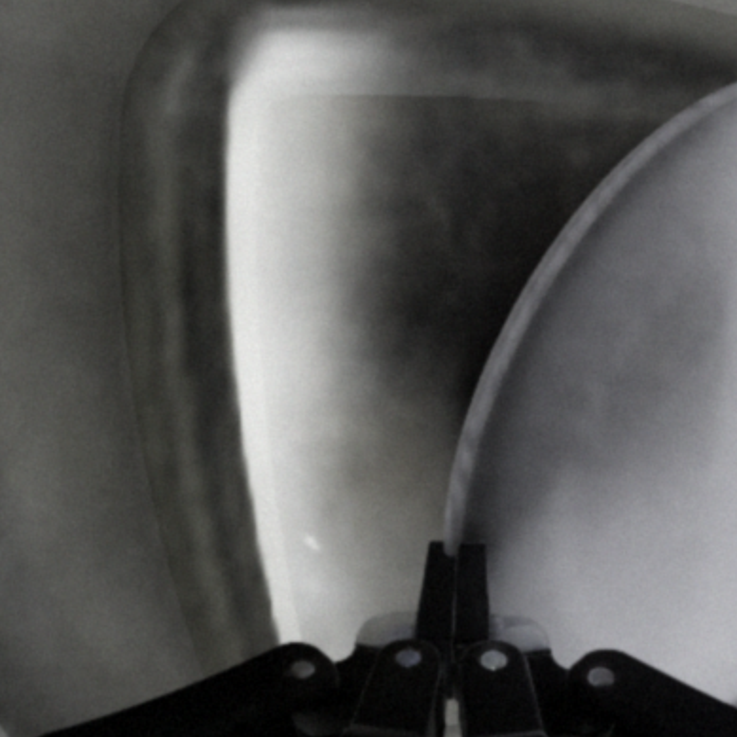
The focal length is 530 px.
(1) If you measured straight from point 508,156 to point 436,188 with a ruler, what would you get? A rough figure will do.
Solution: My estimate is 1 in.
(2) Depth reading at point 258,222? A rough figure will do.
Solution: It's about 6 in away.
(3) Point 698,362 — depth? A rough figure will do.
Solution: Its depth is about 5 in.
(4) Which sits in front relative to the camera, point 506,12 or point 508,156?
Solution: It's point 506,12.
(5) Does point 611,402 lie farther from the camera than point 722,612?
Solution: No
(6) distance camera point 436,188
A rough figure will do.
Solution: About 6 in.
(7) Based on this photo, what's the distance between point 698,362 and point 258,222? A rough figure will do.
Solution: Roughly 5 in.
